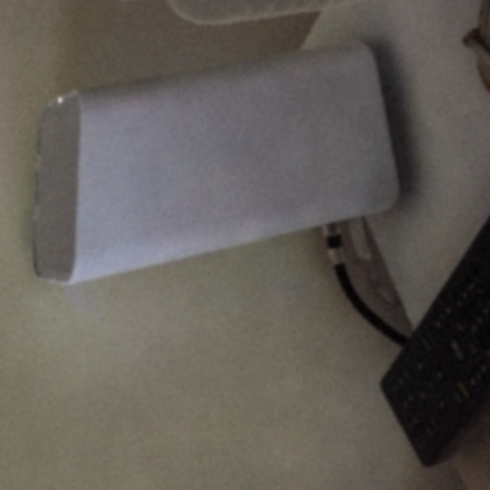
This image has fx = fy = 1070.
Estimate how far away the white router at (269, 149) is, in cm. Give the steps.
Real size ≈ 22.0 cm
Opposite edges: (36, 192), (403, 125)
Size in pixels = √((403 − 36)² + (192 − 125)²) = 373 px
Distance = focal length × real size ÷ size in pixels = 1070 × 22.0 ÷ 373 = 63.1 cm
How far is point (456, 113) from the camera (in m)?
0.584
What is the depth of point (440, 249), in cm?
62.4
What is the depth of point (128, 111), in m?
0.575
